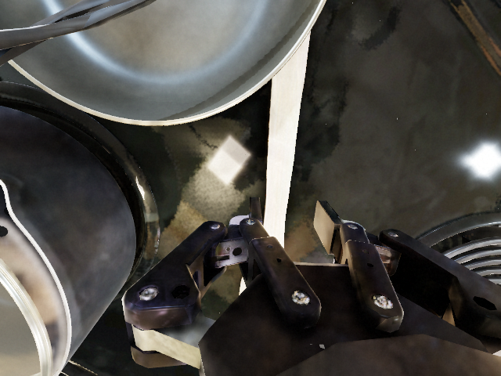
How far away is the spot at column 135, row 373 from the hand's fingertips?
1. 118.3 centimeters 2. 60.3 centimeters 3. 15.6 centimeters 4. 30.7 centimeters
4
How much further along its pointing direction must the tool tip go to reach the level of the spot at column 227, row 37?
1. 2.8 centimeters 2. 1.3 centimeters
1
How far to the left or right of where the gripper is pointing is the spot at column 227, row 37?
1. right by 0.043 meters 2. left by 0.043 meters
2
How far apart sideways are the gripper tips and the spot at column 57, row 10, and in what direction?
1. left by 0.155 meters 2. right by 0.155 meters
1
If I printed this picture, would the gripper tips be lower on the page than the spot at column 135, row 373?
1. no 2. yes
1
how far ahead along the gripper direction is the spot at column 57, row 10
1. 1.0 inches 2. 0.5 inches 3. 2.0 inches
1
